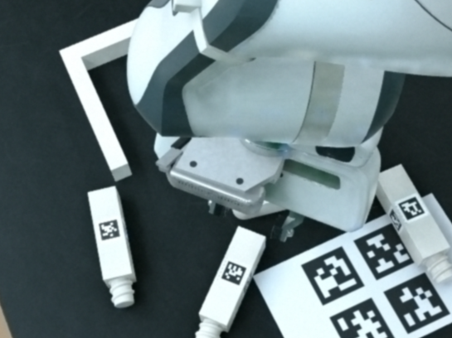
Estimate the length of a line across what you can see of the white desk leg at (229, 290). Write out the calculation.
Real size ≈ 3.5 cm
Endpoints: (212, 283), (243, 296)
Size in pixels = √((243 − 212)² + (296 − 283)²) = 34 px
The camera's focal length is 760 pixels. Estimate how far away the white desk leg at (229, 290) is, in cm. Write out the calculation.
Depth = focal length × real size / size in pixels = 760 × 3.5 / 34 = 78.2 cm
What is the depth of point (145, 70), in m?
0.472
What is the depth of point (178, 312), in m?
0.781
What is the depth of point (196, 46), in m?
0.382
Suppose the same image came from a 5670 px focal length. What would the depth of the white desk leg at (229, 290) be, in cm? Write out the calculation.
Depth = focal length × real size / size in pixels = 5670 × 3.5 / 34 = 583.7 cm
